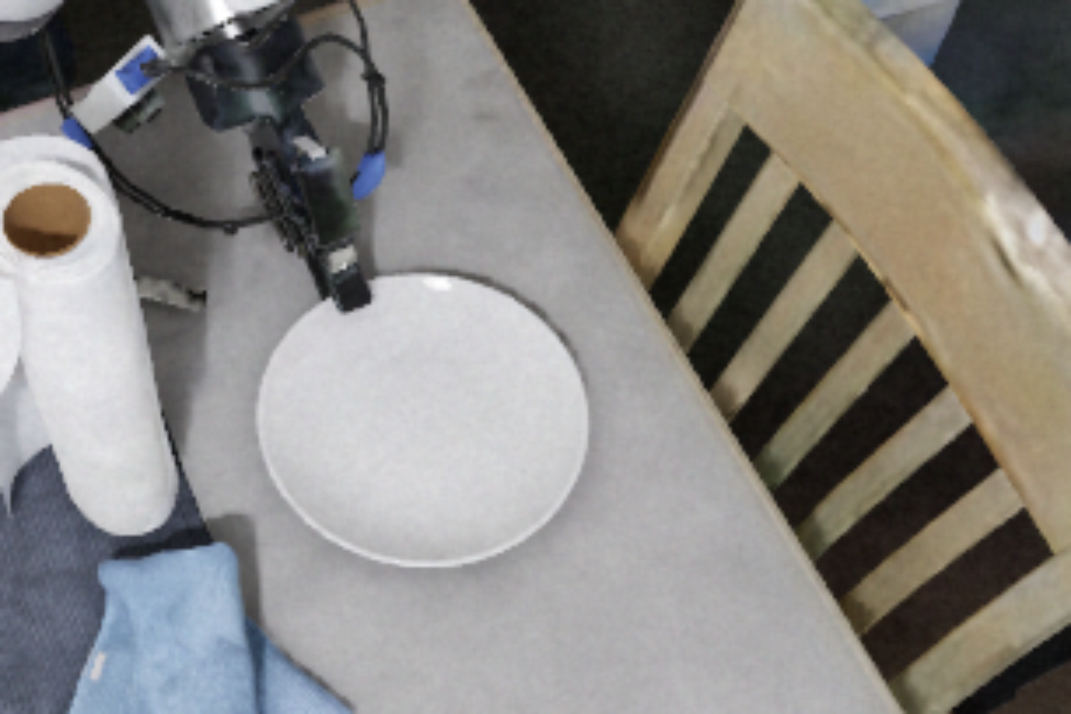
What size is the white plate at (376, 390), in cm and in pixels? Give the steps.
Real span ≈ 19.7 cm
Edge pixels: (255, 420), (588, 420)
Span in pixels = 588 - 255 = 333 px
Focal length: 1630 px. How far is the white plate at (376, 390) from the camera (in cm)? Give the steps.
Distance from the camera = focal length × real span / span in pixels = 1630 × 19.7 / 333 = 96.4 cm
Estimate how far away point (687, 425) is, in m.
0.995
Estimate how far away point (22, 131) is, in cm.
109.5
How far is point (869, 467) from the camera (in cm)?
104.6
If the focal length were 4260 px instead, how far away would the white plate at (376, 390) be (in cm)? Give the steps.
Distance from the camera = focal length × real span / span in pixels = 4260 × 19.7 / 333 = 252.0 cm
